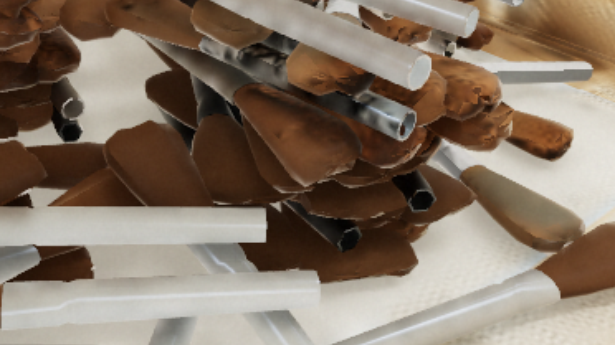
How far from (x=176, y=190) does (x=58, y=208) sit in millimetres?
16

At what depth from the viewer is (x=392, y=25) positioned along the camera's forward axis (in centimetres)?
18.6

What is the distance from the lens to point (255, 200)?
115mm

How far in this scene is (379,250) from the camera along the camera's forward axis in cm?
12.0

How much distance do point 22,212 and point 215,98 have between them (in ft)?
0.146

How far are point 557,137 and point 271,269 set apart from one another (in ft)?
0.218

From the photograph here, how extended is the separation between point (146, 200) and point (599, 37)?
137 millimetres

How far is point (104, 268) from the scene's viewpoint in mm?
117

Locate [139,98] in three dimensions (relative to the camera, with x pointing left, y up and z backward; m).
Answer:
(0.034, 0.015, -0.162)

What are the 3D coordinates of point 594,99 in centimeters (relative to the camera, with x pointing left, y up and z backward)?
(-6.3, 1.6, -18.3)

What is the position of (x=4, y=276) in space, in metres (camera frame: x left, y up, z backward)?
(0.038, -0.013, -0.101)

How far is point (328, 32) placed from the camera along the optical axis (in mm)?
102

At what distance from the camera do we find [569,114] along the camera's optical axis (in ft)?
0.577

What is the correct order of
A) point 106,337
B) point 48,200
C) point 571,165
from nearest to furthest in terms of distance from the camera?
1. point 106,337
2. point 48,200
3. point 571,165

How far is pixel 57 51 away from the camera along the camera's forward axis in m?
0.141

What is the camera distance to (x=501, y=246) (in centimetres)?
13.2

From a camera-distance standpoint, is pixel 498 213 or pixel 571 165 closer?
pixel 498 213

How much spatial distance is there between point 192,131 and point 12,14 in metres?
0.036

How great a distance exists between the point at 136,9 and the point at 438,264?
6.2 centimetres

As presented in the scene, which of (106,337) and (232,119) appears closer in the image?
(106,337)

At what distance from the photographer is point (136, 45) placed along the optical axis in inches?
7.22

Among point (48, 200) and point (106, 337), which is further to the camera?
point (48, 200)

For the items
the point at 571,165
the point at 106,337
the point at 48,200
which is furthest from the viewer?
the point at 571,165
